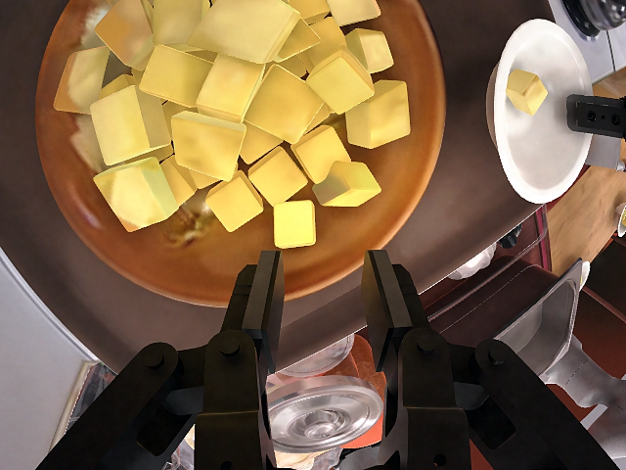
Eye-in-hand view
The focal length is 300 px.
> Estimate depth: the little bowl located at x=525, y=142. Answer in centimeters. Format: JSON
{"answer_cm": 14.1}
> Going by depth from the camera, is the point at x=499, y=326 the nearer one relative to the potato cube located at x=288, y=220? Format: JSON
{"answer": false}
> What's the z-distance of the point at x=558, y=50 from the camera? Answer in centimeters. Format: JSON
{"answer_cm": 9.9}
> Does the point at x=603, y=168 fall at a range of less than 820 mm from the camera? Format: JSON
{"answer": true}
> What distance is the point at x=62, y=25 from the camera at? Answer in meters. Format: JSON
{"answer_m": 0.074}
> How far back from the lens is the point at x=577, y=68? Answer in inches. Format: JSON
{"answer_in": 4.0}
